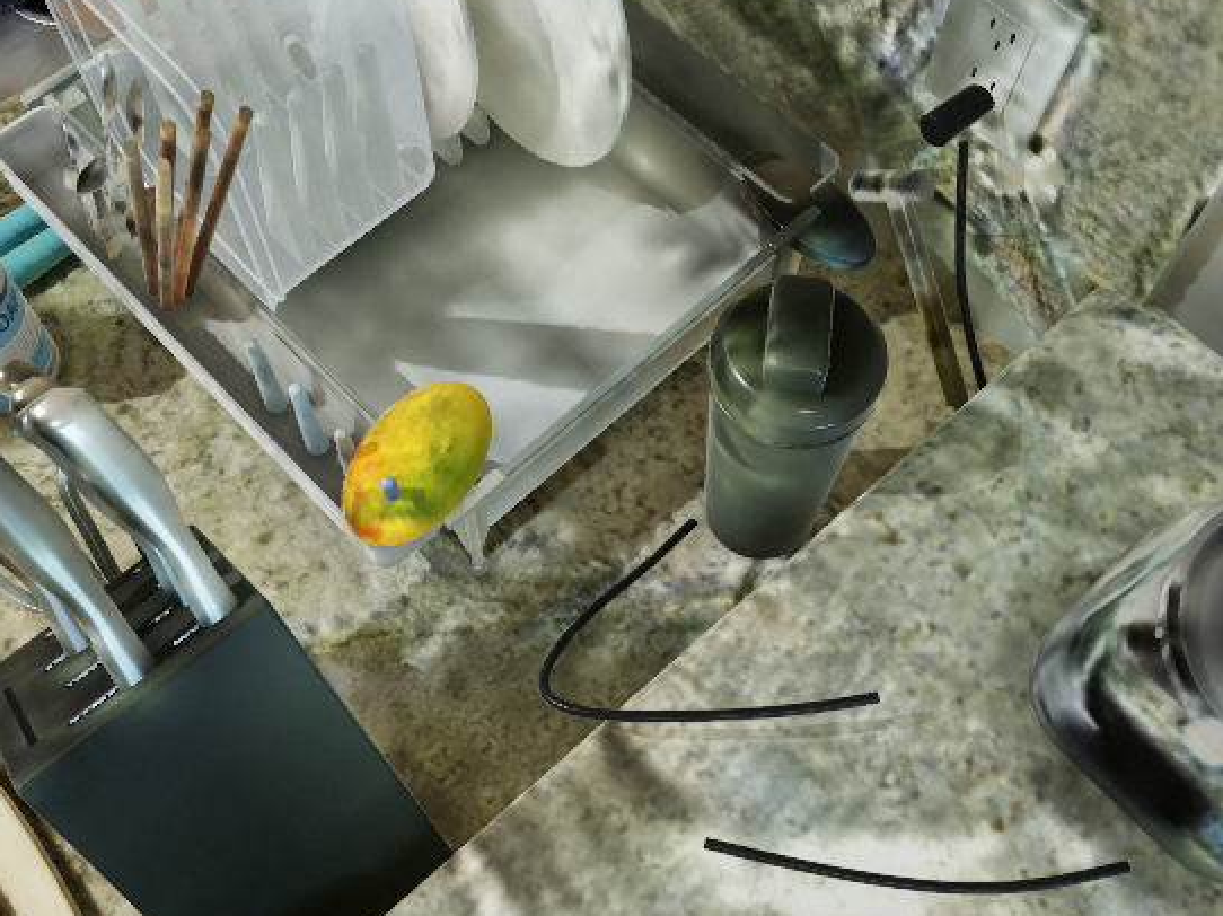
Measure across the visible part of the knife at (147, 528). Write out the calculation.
Physical span: about 12.4 cm
Endpoints: (51, 389), (212, 622)
Span in the image = sqrt((212 - 51)^2 + (622 - 389)^2) = 283 px
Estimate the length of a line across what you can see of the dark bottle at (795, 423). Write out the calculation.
Physical span: about 8.7 cm
Endpoints: (706, 377), (848, 451)
Span in the image = sqrt((848 - 706)^2 + (451 - 377)^2) = 160 px
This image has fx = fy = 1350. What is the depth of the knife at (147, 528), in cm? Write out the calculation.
Distance from the camera = focal length * physical span / span in the image = 1350 * 12.4 / 283 = 59.2 cm
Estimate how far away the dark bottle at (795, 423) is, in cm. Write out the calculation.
Distance from the camera = focal length * physical span / span in the image = 1350 * 8.7 / 160 = 73.4 cm
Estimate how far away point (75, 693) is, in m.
0.59
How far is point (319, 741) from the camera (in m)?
0.63
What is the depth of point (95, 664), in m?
0.60
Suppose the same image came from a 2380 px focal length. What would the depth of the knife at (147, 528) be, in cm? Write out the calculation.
Distance from the camera = focal length * physical span / span in the image = 2380 * 12.4 / 283 = 104.3 cm
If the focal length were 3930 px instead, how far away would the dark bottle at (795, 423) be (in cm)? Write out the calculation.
Distance from the camera = focal length * physical span / span in the image = 3930 * 8.7 / 160 = 213.7 cm
